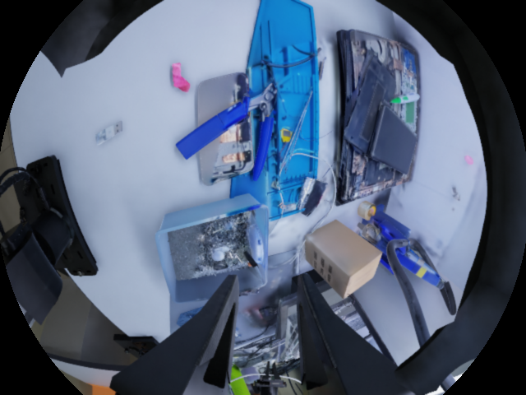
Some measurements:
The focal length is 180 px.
The up/down offset of the dark cover plate at 366,99 from the tool axis, in the gripper's own frame, is 11.7 cm up.
Relative to the jaws, the side-to-side position of the dark cover plate at 366,99 is 15.2 cm to the right.
Looking down the gripper's axis, the fingertips are behind the small bent pink strip at 178,79 by 14.2 cm.
The lateral correction needed for the point at 260,249 is to the left.
